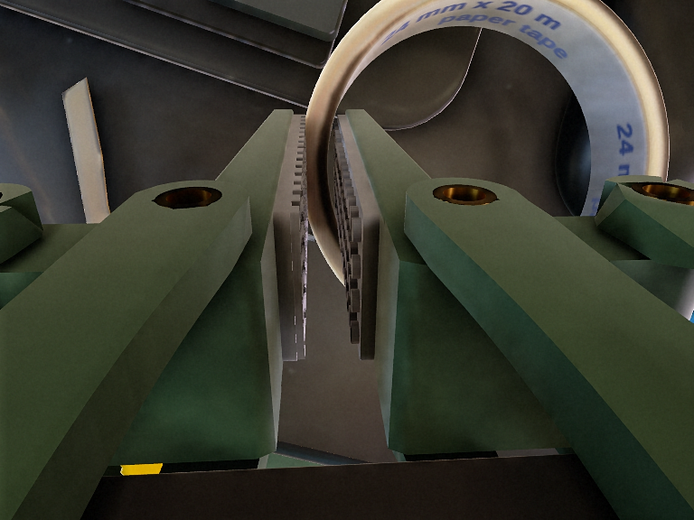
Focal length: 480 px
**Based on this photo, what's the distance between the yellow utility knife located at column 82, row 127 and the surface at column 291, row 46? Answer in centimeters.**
about 9 centimeters

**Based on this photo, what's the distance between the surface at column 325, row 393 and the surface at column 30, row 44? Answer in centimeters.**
about 18 centimeters

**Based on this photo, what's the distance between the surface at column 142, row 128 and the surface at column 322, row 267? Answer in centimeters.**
about 9 centimeters

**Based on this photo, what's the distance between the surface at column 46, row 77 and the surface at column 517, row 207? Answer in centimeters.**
about 20 centimeters

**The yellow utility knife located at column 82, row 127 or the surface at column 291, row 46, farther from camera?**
the yellow utility knife located at column 82, row 127

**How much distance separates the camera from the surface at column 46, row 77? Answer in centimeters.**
about 18 centimeters

